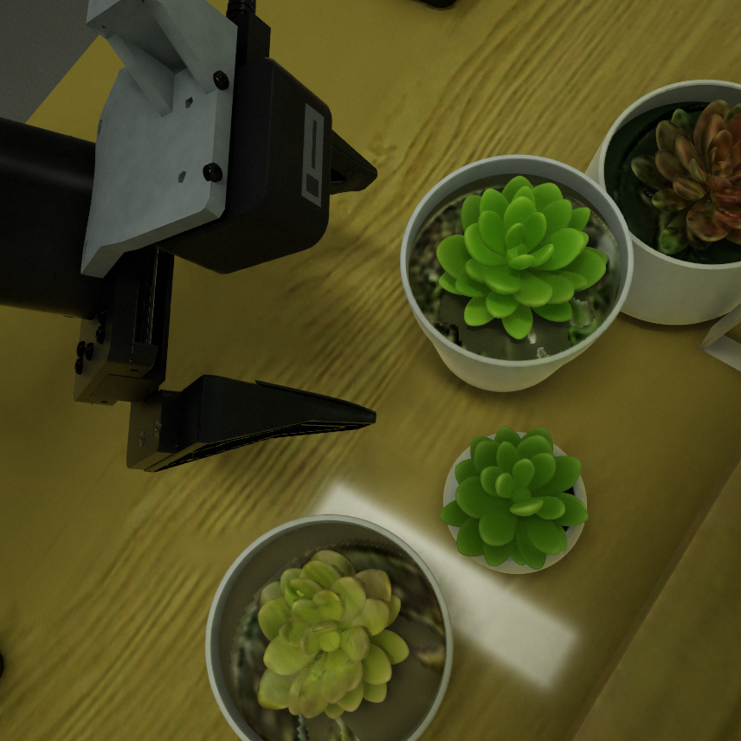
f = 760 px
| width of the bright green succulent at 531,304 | 9.4 cm |
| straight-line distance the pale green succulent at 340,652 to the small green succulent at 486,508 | 8.8 cm |
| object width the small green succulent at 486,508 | 6.3 cm |
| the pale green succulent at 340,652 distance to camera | 27.2 cm |
